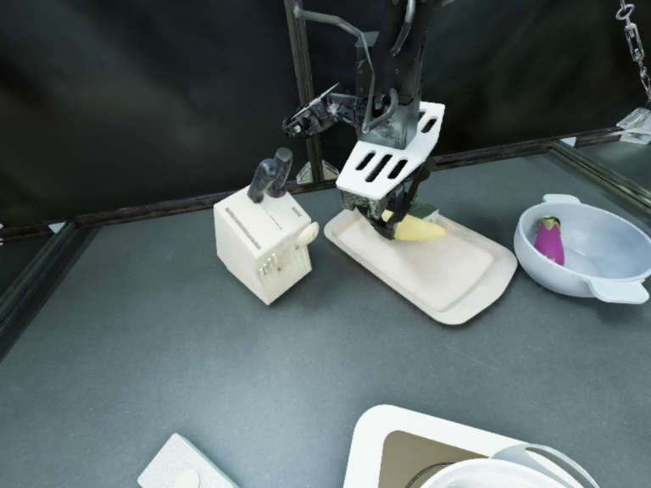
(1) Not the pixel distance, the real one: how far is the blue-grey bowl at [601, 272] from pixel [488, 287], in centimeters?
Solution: 13.3 cm
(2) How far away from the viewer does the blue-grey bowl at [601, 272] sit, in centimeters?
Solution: 31.9 cm
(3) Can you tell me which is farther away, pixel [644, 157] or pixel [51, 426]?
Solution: pixel [644, 157]
